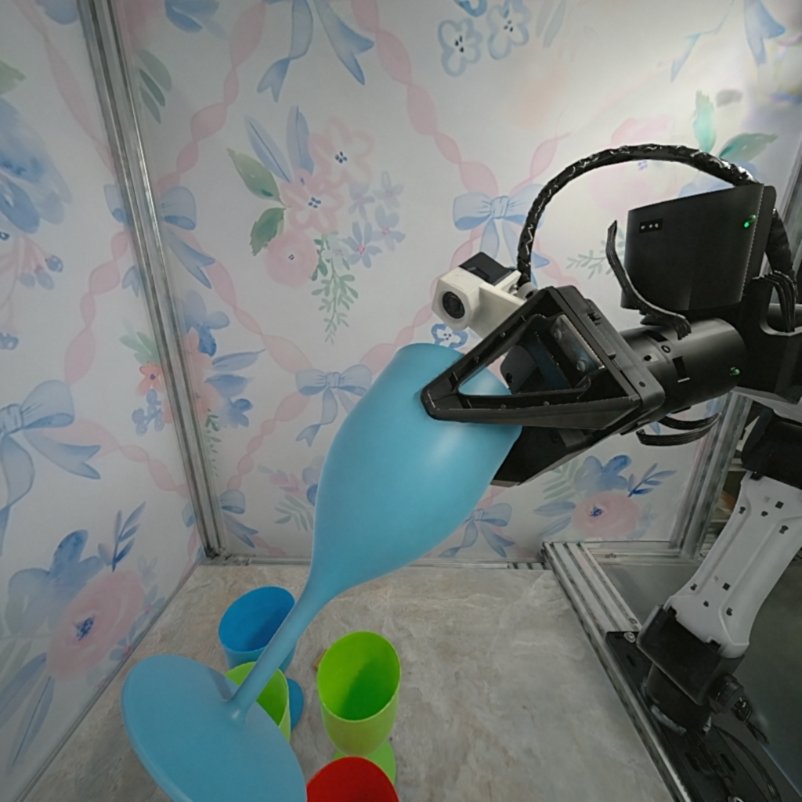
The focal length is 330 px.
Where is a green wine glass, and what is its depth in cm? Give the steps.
Pixel: (367, 724)
Edge pixels: (320, 704), (396, 708)
Span in the image = sqrt((396 - 320)^2 + (708 - 704)^2) = 76 px
Physical span: about 7.5 cm
Distance = focal length * physical span / span in the image = 330 * 7.5 / 76 = 32.6 cm
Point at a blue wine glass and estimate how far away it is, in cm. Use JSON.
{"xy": [377, 527], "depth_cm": 13.0}
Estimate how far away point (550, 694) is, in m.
0.46
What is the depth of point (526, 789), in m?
0.37
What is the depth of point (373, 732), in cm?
30.6
